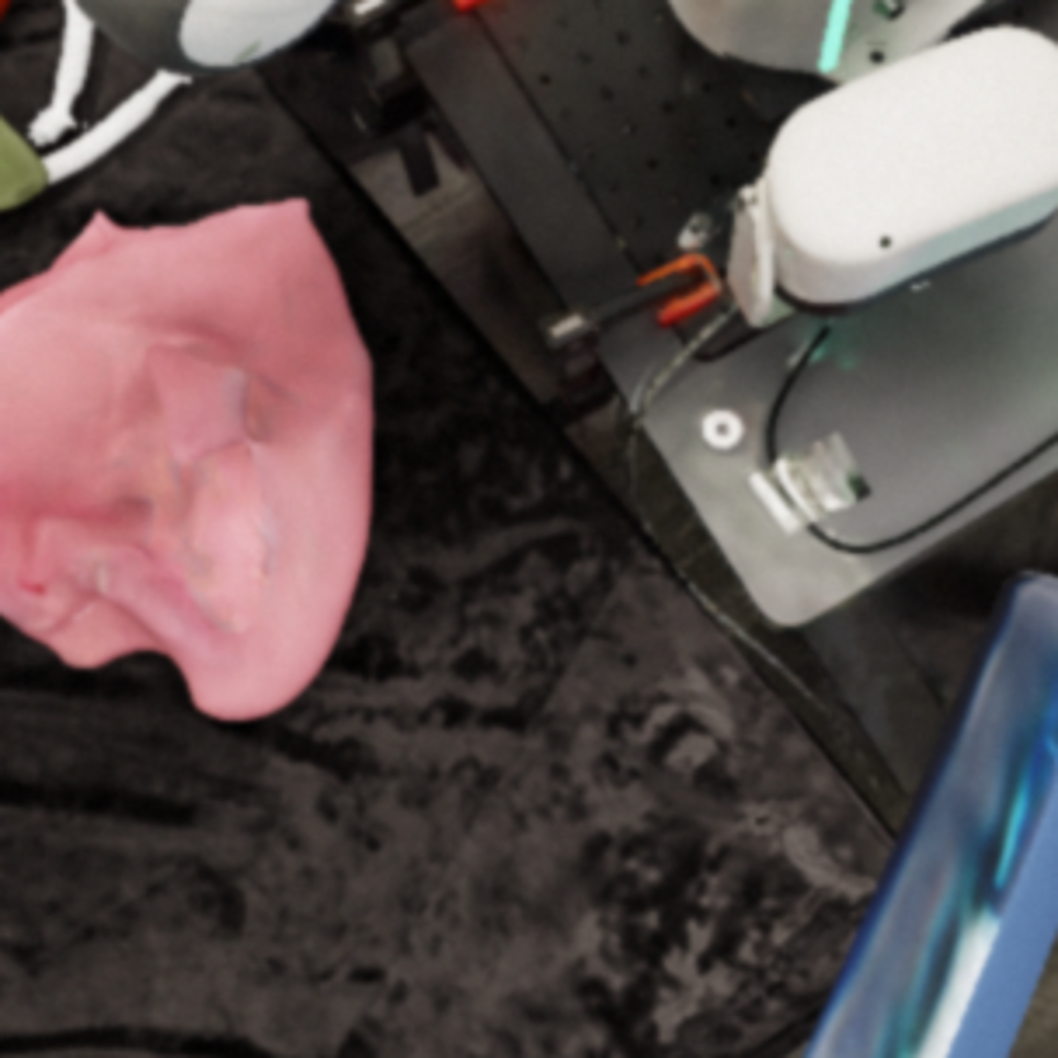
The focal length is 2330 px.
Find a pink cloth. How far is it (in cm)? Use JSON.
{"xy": [95, 523], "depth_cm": 115.0}
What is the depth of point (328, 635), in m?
1.16
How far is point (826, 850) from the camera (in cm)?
115.5
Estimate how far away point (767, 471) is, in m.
1.26
